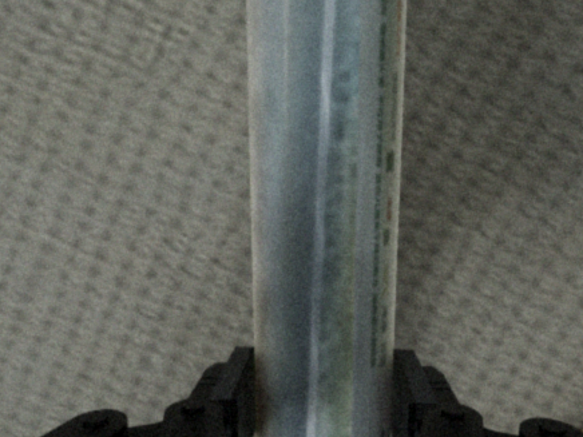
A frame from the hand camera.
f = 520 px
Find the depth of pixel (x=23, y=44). 22.0 centimeters
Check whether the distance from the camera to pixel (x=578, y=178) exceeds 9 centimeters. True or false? true
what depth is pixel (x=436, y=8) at 20.6 centimeters
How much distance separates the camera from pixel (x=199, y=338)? 22.9 centimeters
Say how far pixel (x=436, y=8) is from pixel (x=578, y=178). 8.9 centimeters
